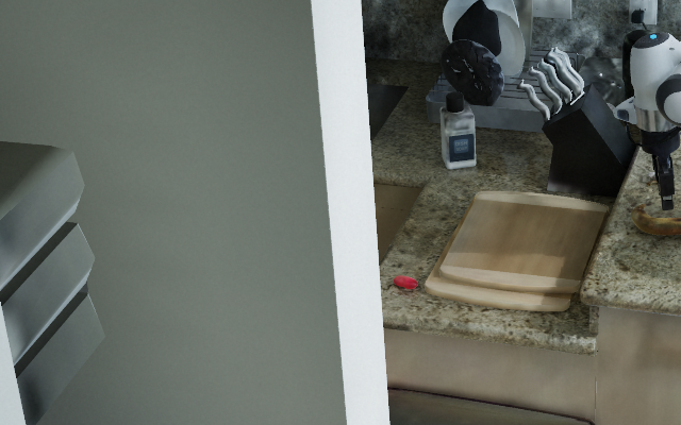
Operator: If I drew a straight line from the banana at (640, 215) to the wooden cutting board at (499, 227), how long would it be?
a: 0.34 m
b: 0.08 m
c: 0.17 m
d: 0.70 m
Robot: a
Operator: what is distance between the knife at (550, 69) and the bottle at (460, 124)
a: 0.27 m
b: 0.14 m
c: 0.19 m
d: 0.10 m
Robot: a
Operator: i wonder if the bottle at (460, 124) is wider than 0.2 m
a: Yes
b: No
Robot: b
Operator: How far does the wooden cutting board at (499, 227) lie from the point of view of this shot?
a: 3.49 m
b: 5.95 m
Robot: a
